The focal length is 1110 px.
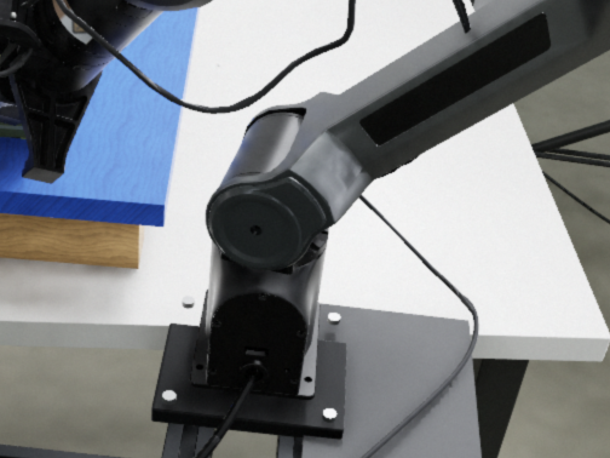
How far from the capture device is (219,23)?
3.903ft

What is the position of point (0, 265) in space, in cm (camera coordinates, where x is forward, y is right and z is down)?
(84.1, -23.1, 2.8)

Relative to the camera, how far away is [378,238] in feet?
3.017

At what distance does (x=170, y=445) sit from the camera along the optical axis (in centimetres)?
69.7

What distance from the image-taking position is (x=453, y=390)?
0.757 meters

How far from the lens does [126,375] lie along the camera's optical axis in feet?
5.909

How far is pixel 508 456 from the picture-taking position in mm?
1749

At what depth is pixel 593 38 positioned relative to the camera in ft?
1.809

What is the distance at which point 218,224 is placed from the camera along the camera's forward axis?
24.97 inches

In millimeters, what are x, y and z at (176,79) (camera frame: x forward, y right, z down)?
(934, -108, -125)

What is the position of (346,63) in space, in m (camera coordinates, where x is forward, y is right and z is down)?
(1.150, 0.043, -0.169)

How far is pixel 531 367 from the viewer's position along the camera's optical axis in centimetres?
191.9
